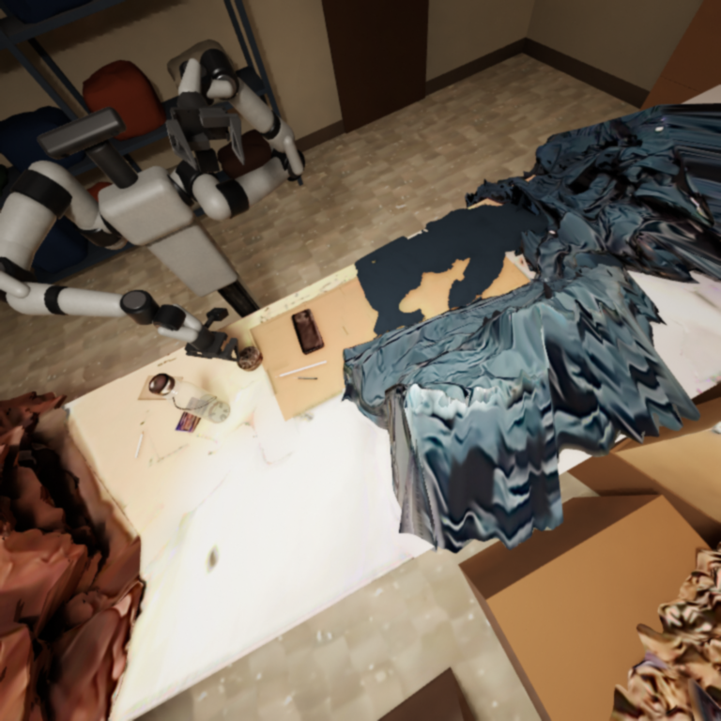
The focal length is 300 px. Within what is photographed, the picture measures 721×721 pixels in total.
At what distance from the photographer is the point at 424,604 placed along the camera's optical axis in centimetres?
138.4

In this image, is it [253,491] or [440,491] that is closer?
[440,491]

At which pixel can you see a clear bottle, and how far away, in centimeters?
[184,397], 76.4 centimeters

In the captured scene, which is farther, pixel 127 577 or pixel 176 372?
pixel 176 372

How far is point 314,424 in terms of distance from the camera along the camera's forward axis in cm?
88.9

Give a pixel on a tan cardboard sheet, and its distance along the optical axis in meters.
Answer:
[344, 306], 1.055 meters

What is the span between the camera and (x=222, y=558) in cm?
77.3

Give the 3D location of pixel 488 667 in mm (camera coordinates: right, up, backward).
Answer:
(542, -1301, -1263)

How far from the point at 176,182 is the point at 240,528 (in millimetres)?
951

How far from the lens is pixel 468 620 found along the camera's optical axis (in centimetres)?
133.7

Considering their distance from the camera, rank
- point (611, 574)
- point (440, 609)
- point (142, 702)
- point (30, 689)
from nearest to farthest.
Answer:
point (30, 689)
point (142, 702)
point (611, 574)
point (440, 609)

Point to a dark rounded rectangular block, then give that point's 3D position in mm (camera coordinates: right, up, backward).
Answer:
[308, 331], at (-177, 97, -1013)

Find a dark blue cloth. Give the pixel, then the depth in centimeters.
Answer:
(415, 255), 107.2 centimeters

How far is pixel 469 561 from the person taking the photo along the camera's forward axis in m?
1.36

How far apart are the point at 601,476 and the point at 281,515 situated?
1.38 m

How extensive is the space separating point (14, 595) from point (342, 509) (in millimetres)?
671

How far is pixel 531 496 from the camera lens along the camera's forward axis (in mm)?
688

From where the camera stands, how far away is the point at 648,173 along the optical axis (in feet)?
2.79

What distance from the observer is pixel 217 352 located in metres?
0.78

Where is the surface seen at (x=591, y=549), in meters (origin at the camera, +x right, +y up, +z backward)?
(0.713, -0.583, -0.919)

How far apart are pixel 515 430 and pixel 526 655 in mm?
720
